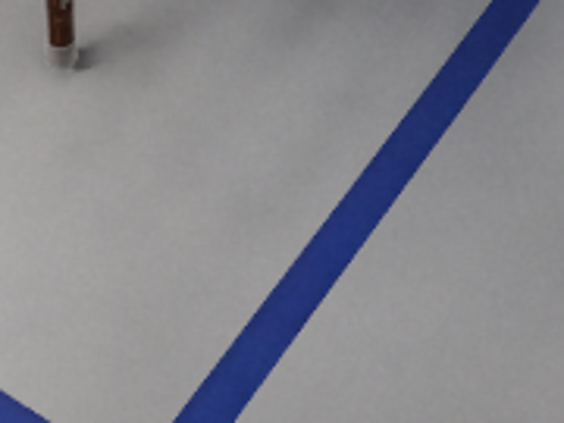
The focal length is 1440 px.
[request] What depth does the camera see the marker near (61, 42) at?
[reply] approx. 78.6 cm
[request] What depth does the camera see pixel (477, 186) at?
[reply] approx. 78.7 cm
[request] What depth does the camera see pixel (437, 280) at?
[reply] approx. 74.6 cm
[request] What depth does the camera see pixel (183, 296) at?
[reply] approx. 72.2 cm
